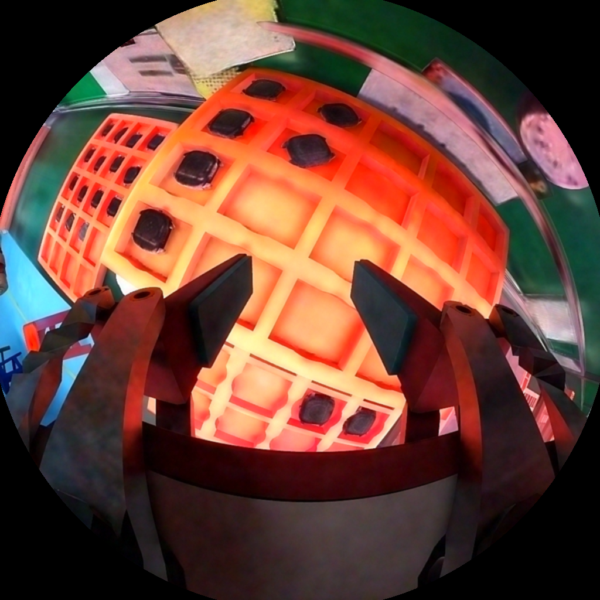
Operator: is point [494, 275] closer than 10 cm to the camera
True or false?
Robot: False
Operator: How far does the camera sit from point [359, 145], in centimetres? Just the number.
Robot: 18.8
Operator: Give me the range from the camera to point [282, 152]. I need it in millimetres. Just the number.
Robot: 196
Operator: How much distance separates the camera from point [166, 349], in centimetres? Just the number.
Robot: 3.7
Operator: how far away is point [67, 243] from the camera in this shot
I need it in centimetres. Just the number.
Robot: 29.6
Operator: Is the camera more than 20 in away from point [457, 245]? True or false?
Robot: False
